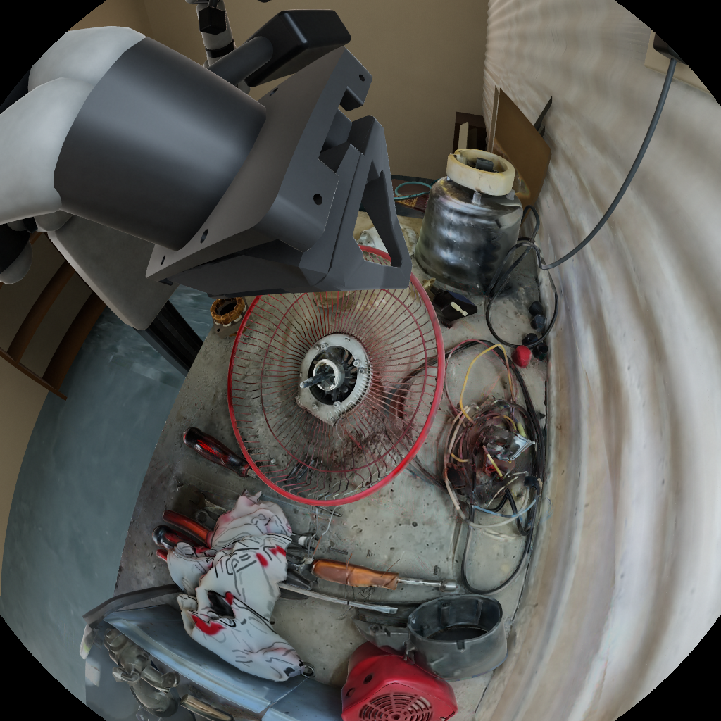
<question>What's the distance from my viewpoint to the red handled pliers @ (x=174, y=518)? (Unit: cm)</question>
<answer>Around 29.9 cm</answer>
<question>Please report the distance between the lens and the grey mixer jar @ (x=486, y=211). (Unit: cm)</question>
<answer>Around 35.5 cm</answer>
<question>Say the depth of the red wire fan guard @ (x=324, y=386). (Unit: cm)</question>
<answer>Around 33.6 cm</answer>
<question>Can you tell how far the spot at pixel (x=387, y=688) is from the camera? (Unit: cm)</question>
<answer>Around 14.5 cm</answer>
<question>Distance of the spot at pixel (x=135, y=170) from the lens? (Unit: cm)</question>
<answer>Around 4.6 cm</answer>
